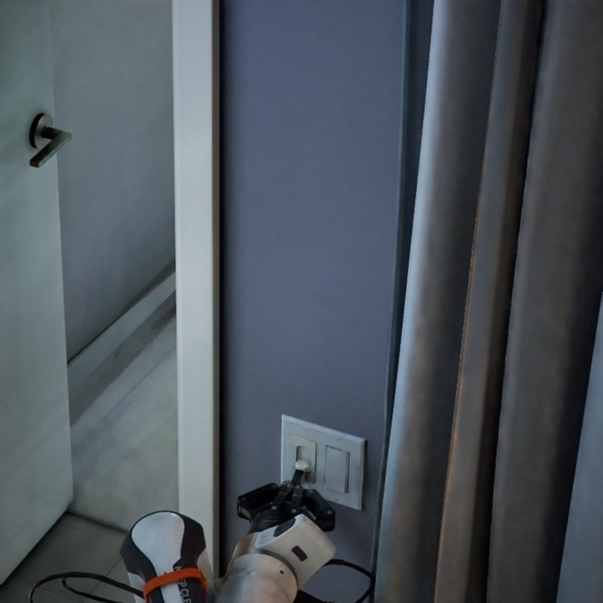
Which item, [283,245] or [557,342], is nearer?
[557,342]

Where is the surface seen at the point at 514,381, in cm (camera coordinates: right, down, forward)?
(23.9, 9.0, 227.4)

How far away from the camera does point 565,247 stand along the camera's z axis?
2188 millimetres

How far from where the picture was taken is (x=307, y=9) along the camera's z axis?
89.56 inches

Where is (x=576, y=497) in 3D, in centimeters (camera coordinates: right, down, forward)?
(31.1, 22.2, 229.7)

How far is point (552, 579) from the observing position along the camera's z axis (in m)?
2.458

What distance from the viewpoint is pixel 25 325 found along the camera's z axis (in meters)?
3.919

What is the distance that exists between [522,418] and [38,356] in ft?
6.132

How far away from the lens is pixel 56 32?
164.99 inches

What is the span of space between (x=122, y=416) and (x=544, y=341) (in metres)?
2.426

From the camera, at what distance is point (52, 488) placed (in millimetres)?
4219

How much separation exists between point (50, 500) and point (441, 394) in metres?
2.048

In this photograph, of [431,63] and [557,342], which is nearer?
[431,63]

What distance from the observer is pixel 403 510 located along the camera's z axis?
2.400 metres

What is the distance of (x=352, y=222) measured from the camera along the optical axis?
2.395 meters

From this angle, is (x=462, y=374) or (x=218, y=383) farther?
(x=218, y=383)

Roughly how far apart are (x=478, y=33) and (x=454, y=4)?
43 mm
